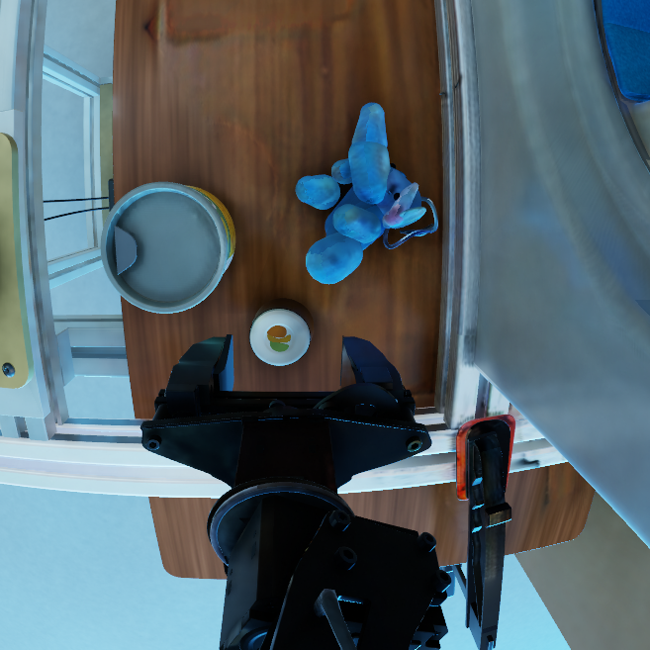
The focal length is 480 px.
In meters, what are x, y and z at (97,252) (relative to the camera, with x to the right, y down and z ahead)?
(-0.427, -0.132, 0.820)

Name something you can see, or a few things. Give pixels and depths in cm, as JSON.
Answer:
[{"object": "blue plush toy", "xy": [396, 199], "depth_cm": 23.7}, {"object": "small short cylinder", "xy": [274, 334], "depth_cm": 26.6}]

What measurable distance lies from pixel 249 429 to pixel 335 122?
7.63 inches

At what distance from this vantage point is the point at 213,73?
9.82 inches

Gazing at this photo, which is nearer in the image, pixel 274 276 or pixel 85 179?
pixel 274 276

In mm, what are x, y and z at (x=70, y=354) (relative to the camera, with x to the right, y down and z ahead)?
(-178, 23, 304)

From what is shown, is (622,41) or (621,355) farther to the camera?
(622,41)

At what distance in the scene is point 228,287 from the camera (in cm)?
28.5

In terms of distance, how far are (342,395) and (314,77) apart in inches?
7.63

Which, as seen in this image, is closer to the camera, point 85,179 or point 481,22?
point 481,22

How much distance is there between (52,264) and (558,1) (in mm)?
705

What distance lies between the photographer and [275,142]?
26.4cm

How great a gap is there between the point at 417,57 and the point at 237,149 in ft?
0.411

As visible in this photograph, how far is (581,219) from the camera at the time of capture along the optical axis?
0.529ft

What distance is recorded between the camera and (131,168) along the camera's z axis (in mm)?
260

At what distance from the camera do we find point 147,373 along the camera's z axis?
0.295 meters

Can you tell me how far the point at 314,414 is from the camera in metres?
0.155

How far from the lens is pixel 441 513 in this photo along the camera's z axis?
345 mm
